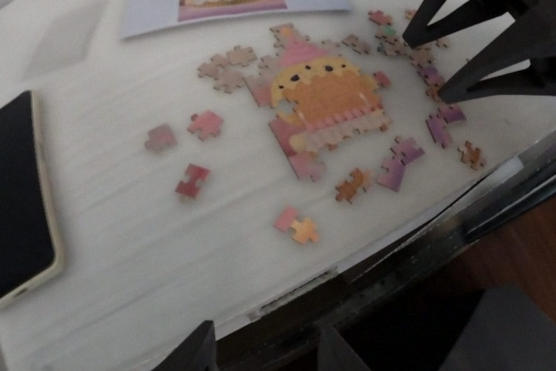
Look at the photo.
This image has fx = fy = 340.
The black smartphone — how far ahead of the fingertips along the approach axis, in millimetres? Tell me briefly.
=> The black smartphone: 89 millimetres.
Compute the distance between the fingertips and the surface at <521, 32>. Measure in millimetres. Answer in a sentence.
=> The surface at <521, 32> is 169 millimetres away.
I need the approach-axis distance from the fingertips to the surface at <397, 208>. Measure in millimetres. Tell me briefly.
=> Still 104 millimetres.
fingers to the surface at <136, 329> how far
Measure in millimetres. Tell me briefly.
=> 103 millimetres, roughly.
Estimate the sideways and vertical offset of the black smartphone from the gripper's line of sight. Measure in millimetres. Tell me briefly.
=> 179 millimetres to the left and 18 millimetres up, roughly.
The surface at <397, 208> sits on which side of the fingers, left or right? Tell me briefly.
=> Right, judging by the image.
